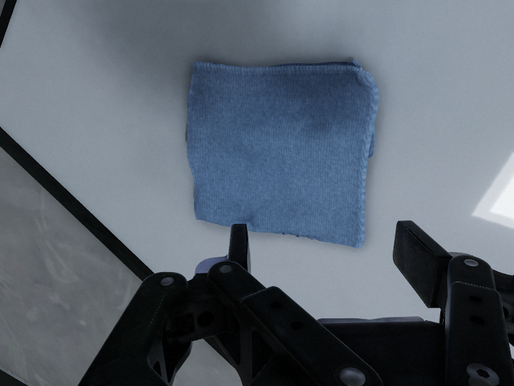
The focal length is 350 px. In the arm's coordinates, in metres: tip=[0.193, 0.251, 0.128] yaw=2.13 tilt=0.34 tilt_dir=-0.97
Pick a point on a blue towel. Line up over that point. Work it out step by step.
Blue towel: pixel (308, 150)
Where the gripper would land: (339, 169)
Gap right in the image ≈ -0.023 m
Gap up in the image ≈ 0.016 m
Image right, in the arm's axes = (cos(yaw), sin(yaw)) = (cos(2.13), sin(2.13)) = (-0.531, 0.848)
Image up, in the arm's axes = (-sin(yaw), cos(yaw)) = (-0.848, -0.531)
Move = gap right × image right + gap up × image up = -0.023 × (-0.531, 0.848) + 0.016 × (-0.848, -0.531) = (-0.001, -0.028) m
Goal = tip + move = (0.193, 0.251) + (-0.001, -0.028) = (0.192, 0.223) m
Distance to move = √((-0.001)² + (-0.028)²) = 0.028 m
Lined up to begin with (within 0.02 m)? 0.028 ≥ 0.02, so no
